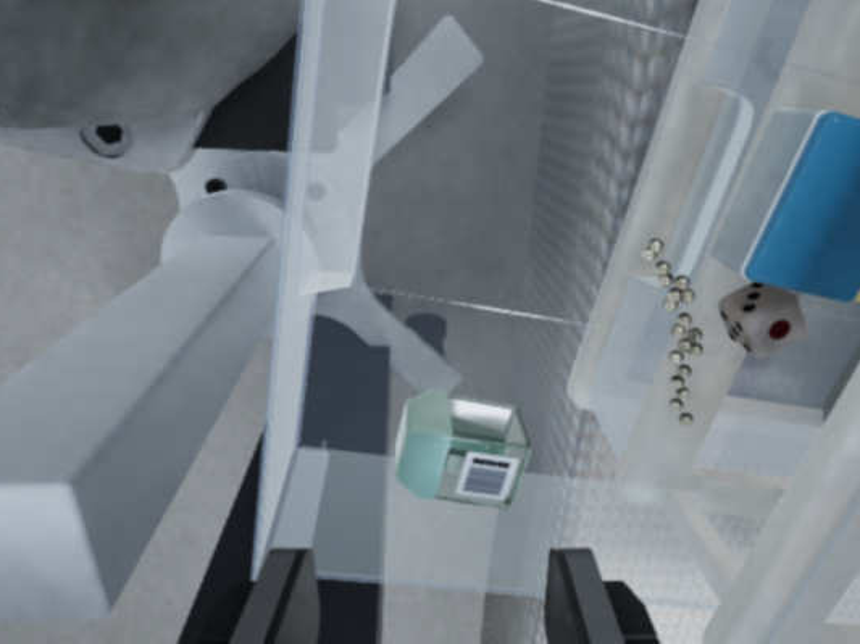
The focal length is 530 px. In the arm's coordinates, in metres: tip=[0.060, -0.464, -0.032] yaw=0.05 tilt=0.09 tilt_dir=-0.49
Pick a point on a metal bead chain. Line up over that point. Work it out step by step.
Metal bead chain: pixel (684, 342)
Spot straight below the gripper: (420, 429)
Offset right in the image ≈ 0.081 m
Offset up in the image ≈ 0.014 m
Image right, in the arm's axes = (cos(yaw), sin(yaw)) = (cos(0.05), sin(0.05)) = (0.999, 0.050)
Image up, in the arm's axes = (-sin(yaw), cos(yaw)) = (-0.050, 0.999)
Move = offset right × image right + offset up × image up = 0.081 × (0.999, 0.050) + 0.014 × (-0.050, 0.999) = (0.080, 0.018) m
Goal = tip + move = (0.060, -0.464) + (0.080, 0.018) = (0.140, -0.446) m
Distance to move = √(0.080² + 0.018²) = 0.082 m
Already lined up (within 0.02 m)? 0.082 ≥ 0.02, so no
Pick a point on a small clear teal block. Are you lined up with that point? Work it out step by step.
Small clear teal block: pixel (484, 426)
Spot straight below the gripper: (420, 429)
Offset right in the image ≈ 0.019 m
Offset up in the image ≈ -0.003 m
Image right, in the arm's axes = (cos(yaw), sin(yaw)) = (cos(0.05), sin(0.05)) = (0.999, 0.050)
Image up, in the arm's axes = (-sin(yaw), cos(yaw)) = (-0.050, 0.999)
Move = offset right × image right + offset up × image up = 0.019 × (0.999, 0.050) + (-0.003) × (-0.050, 0.999) = (0.019, -0.002) m
Goal = tip + move = (0.060, -0.464) + (0.019, -0.002) = (0.079, -0.466) m
Distance to move = √(0.019² + (-0.002)²) = 0.019 m
Lined up (within 0.02 m)? 0.019 < 0.02, so yes
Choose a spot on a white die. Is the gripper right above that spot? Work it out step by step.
White die: pixel (770, 323)
Spot straight below the gripper: (420, 429)
Offset right in the image ≈ 0.096 m
Offset up in the image ≈ 0.026 m
Image right, in the arm's axes = (cos(yaw), sin(yaw)) = (cos(0.05), sin(0.05)) = (0.999, 0.050)
Image up, in the arm's axes = (-sin(yaw), cos(yaw)) = (-0.050, 0.999)
Move = offset right × image right + offset up × image up = 0.096 × (0.999, 0.050) + 0.026 × (-0.050, 0.999) = (0.095, 0.031) m
Goal = tip + move = (0.060, -0.464) + (0.095, 0.031) = (0.155, -0.433) m
Distance to move = √(0.095² + 0.031²) = 0.100 m
Lined up (within 0.02 m)? 0.100 ≥ 0.02, so no
